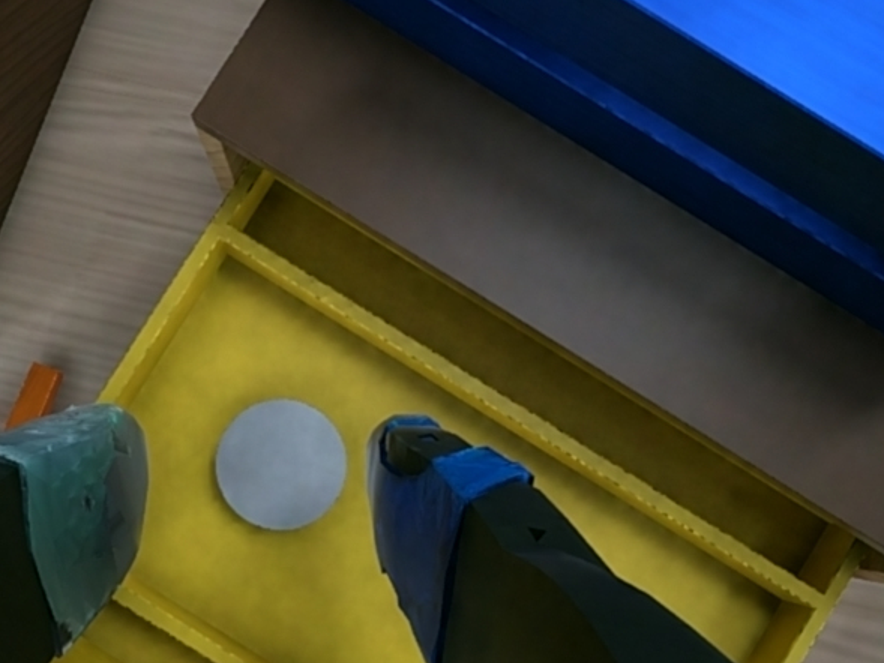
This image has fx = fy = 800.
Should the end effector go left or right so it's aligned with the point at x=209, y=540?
left
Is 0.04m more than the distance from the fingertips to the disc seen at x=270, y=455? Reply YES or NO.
YES
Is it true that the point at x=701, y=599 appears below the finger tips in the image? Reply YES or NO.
YES.
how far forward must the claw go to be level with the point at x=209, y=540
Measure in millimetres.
9mm more.
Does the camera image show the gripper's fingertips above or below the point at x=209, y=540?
In the camera image, the gripper's fingertips are above the point at x=209, y=540.
